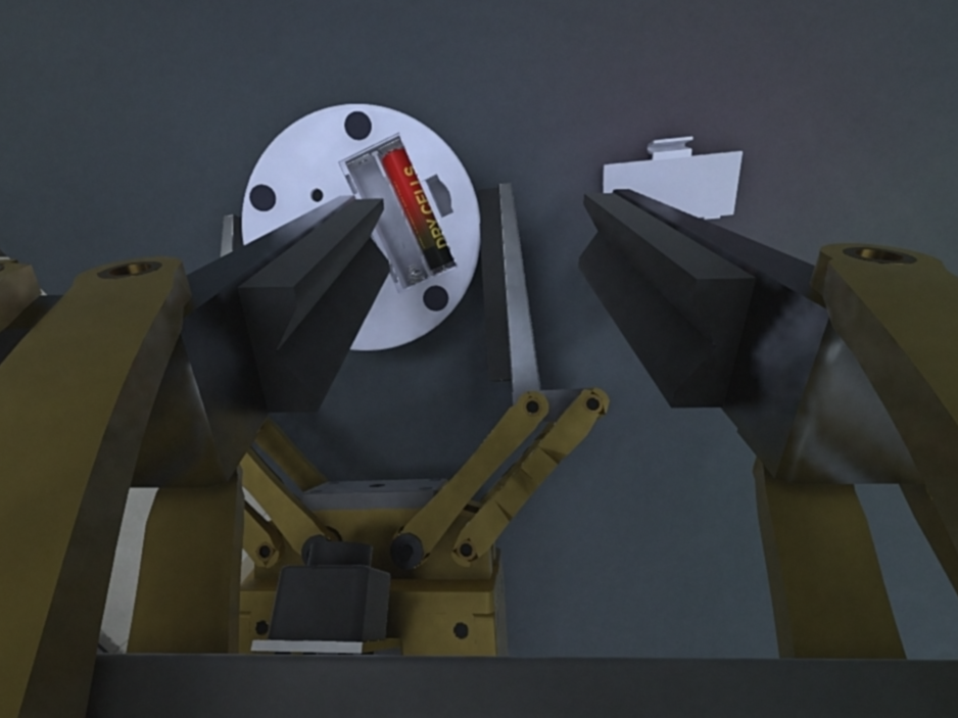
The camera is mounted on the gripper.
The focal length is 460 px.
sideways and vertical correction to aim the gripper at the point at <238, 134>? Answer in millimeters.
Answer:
104 mm to the left and 21 mm up.
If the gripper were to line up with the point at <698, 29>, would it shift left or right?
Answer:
Right, I think.
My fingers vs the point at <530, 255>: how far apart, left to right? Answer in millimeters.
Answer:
21 mm to the right, more or less.
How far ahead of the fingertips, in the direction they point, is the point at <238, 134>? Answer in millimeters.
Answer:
Still 86 mm.
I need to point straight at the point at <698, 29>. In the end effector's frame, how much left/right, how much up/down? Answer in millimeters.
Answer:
Move 80 mm to the right and 57 mm up.
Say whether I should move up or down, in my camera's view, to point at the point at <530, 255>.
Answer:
Down, in the camera frame.
